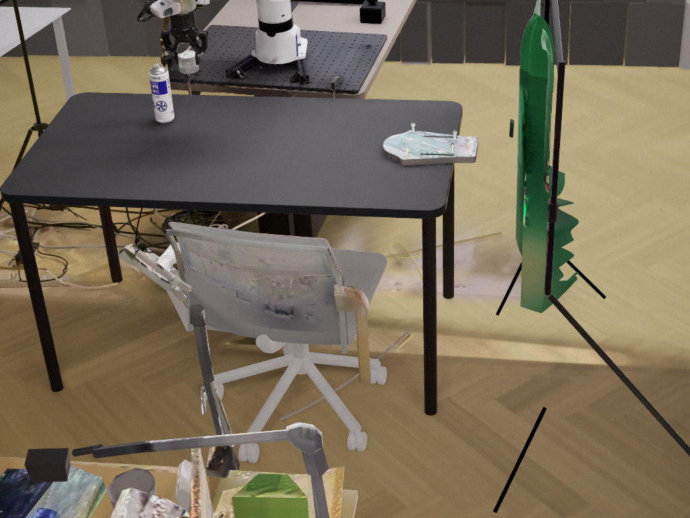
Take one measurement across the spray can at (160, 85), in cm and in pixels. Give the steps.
Physical span: about 18.9 cm
Edge pixels: (157, 63), (165, 122)
Apparent span = sqrt((165 - 157)^2 + (122 - 63)^2) = 60 px
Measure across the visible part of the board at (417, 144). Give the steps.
Physical span: about 27.7 cm
Edge pixels: (383, 144), (478, 144)
Apparent span = 478 - 383 = 95 px
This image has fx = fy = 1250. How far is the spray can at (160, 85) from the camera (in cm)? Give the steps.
Depth = focal length * physical span / apparent span = 1250 * 18.9 / 60 = 393.8 cm
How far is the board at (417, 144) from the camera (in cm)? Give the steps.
Depth = focal length * physical span / apparent span = 1250 * 27.7 / 95 = 364.5 cm
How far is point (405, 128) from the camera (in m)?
3.81
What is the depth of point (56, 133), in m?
3.90
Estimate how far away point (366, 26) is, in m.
4.50
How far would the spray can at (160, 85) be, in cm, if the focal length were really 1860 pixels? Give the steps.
Depth = focal length * physical span / apparent span = 1860 * 18.9 / 60 = 585.9 cm
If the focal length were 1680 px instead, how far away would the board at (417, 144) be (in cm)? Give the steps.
Depth = focal length * physical span / apparent span = 1680 * 27.7 / 95 = 489.9 cm
